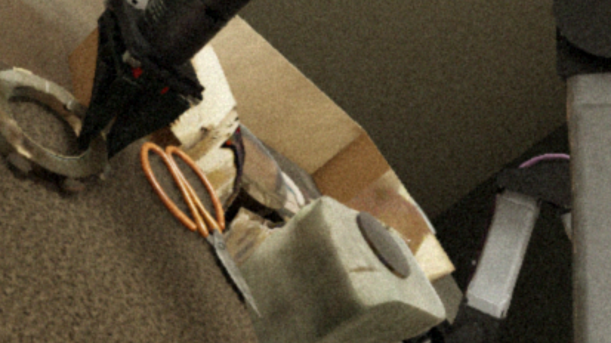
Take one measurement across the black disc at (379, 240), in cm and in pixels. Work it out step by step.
Actual size ≈ 8.8 cm
Endpoints: (359, 213), (407, 277)
Size in the image = √((407 - 359)² + (277 - 213)²) = 80 px
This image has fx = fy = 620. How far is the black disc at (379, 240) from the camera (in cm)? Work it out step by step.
Depth = focal length × actual size / size in the image = 620 × 8.8 / 80 = 68.2 cm
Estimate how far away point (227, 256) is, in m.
0.586
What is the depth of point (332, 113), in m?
1.305
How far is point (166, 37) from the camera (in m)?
0.502
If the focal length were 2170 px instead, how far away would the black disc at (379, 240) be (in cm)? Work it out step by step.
Depth = focal length × actual size / size in the image = 2170 × 8.8 / 80 = 238.7 cm
